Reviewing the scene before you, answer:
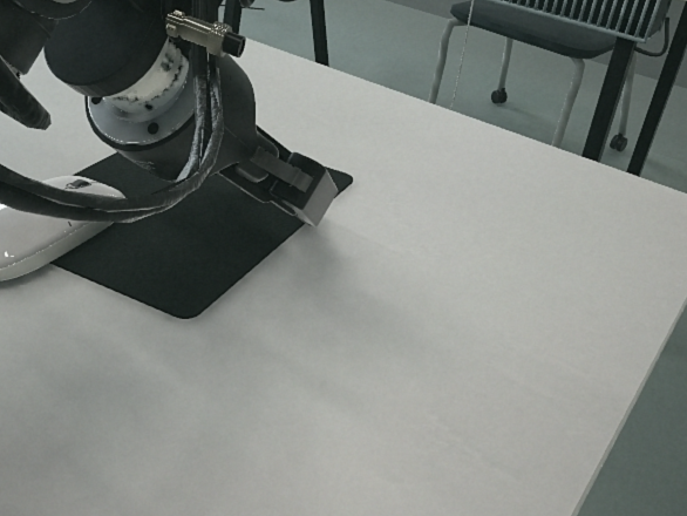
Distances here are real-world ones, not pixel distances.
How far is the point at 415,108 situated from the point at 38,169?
343mm

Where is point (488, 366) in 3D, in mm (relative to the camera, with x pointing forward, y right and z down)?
(391, 79, 60)

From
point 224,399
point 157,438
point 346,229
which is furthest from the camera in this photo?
point 346,229

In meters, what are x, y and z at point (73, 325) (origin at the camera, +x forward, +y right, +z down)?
(0.385, -0.145, 0.036)

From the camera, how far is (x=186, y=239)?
18.06 inches

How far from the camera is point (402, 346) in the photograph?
15.66 inches

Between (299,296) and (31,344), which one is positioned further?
(299,296)

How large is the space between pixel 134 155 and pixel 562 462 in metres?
0.25

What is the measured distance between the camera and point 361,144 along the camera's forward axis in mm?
606

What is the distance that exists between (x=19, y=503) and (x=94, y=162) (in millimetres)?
300

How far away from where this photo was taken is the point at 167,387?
0.35 metres

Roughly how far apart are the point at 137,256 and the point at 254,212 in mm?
90

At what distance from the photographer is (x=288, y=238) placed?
18.74 inches

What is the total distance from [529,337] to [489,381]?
50 mm

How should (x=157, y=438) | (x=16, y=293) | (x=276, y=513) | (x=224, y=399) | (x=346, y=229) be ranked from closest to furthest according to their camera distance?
1. (x=276, y=513)
2. (x=157, y=438)
3. (x=224, y=399)
4. (x=16, y=293)
5. (x=346, y=229)

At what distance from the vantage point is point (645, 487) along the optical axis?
4.219ft

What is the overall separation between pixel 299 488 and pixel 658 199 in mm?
409

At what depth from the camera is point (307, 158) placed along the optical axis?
0.39m

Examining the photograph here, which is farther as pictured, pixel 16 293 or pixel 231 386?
pixel 16 293

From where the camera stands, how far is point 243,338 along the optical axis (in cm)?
39.0

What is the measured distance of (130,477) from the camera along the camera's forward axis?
309 mm

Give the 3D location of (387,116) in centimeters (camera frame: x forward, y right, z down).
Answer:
(66.1, 4.1, -13.0)

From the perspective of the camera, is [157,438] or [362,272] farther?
[362,272]
